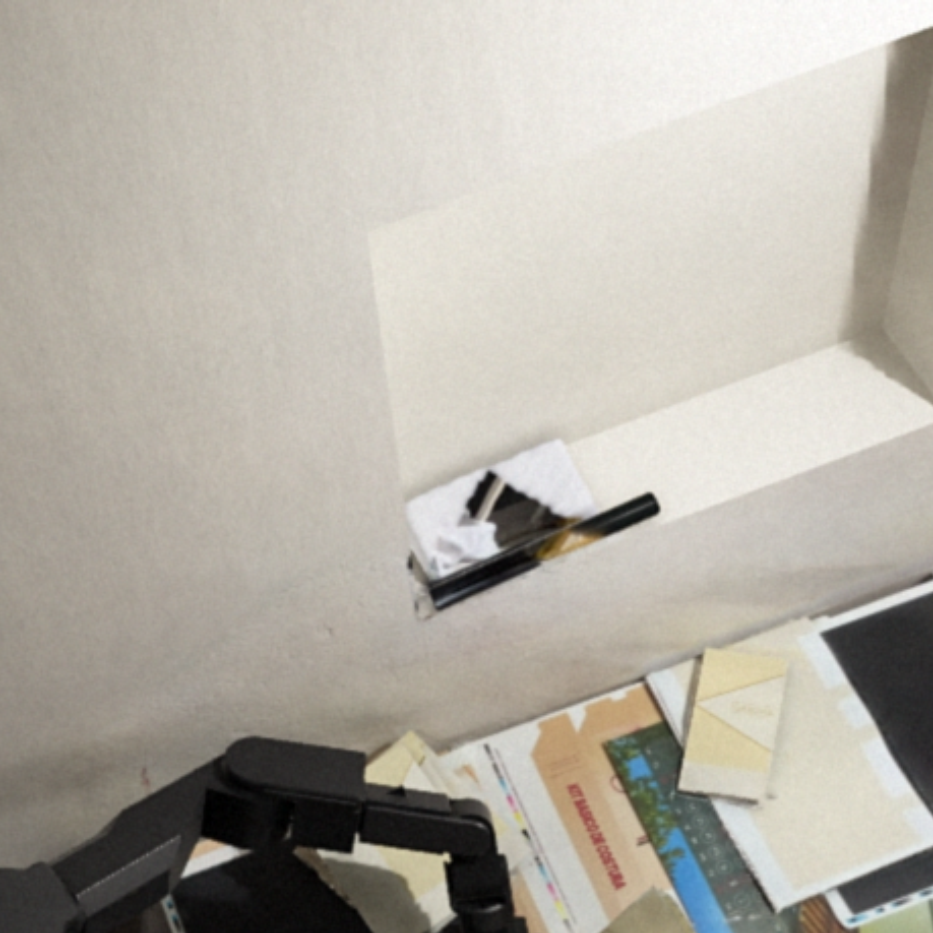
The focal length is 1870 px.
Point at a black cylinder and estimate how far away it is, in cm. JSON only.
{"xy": [600, 531], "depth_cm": 225.3}
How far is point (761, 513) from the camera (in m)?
2.325
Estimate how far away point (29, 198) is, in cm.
156.5
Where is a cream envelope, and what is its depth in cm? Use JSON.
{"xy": [712, 751], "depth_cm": 244.2}
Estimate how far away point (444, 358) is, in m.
2.154
